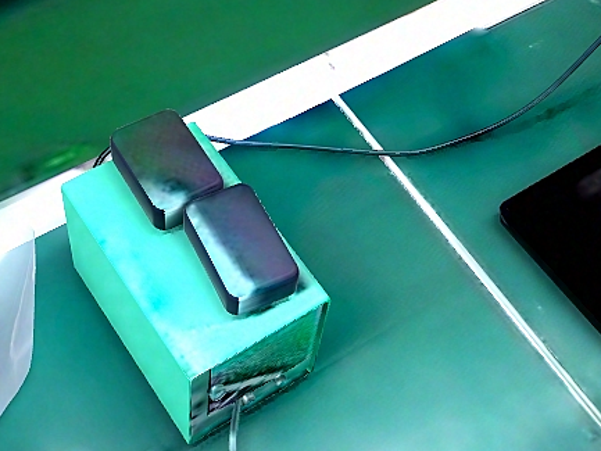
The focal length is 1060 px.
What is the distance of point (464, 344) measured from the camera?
0.642 metres

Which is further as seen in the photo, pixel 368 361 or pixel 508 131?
pixel 508 131

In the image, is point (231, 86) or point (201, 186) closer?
point (201, 186)

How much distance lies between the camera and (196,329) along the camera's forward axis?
0.525 metres

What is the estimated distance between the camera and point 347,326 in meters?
0.641

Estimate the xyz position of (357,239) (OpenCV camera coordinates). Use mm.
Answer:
(36, 9, 674)

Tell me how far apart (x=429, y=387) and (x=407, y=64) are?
0.247m

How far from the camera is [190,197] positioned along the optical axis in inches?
21.19

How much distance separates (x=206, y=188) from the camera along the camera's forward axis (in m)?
0.541

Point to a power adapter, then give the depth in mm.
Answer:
(233, 214), 535 mm

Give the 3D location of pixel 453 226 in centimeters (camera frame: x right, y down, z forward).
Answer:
(9.8, 0.1, 68.6)

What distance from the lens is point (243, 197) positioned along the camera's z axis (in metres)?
0.541

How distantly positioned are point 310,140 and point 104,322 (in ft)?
0.616

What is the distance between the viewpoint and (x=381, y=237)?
67.7 cm

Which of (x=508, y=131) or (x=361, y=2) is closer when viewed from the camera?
(x=508, y=131)

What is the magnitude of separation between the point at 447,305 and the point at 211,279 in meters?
0.184

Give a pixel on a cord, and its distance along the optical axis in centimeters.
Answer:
[269, 143], 70.3 centimeters

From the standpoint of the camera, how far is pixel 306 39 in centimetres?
76.6

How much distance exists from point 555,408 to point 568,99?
0.774 feet
